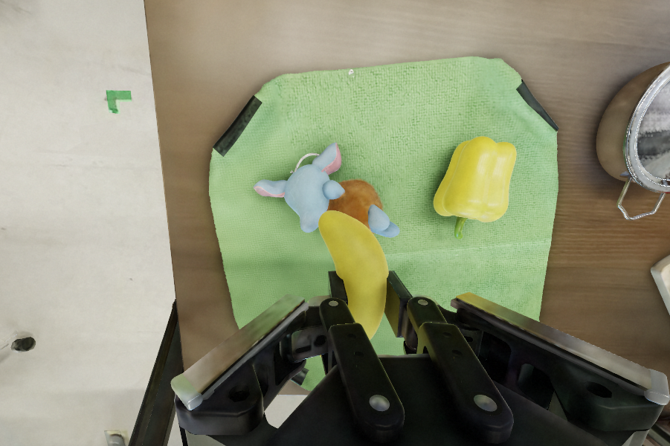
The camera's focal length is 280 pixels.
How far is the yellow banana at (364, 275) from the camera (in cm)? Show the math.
Physical span ≈ 6.5 cm
Endpoints: (340, 211), (381, 320)
Span in the image = √((381 - 340)² + (320 - 211)²) = 116 px
Distance from the camera = focal length × physical span / span in the image = 280 × 6.5 / 116 = 15.7 cm
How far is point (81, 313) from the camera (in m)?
1.053
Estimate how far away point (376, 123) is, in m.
0.218
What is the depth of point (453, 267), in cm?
26.0
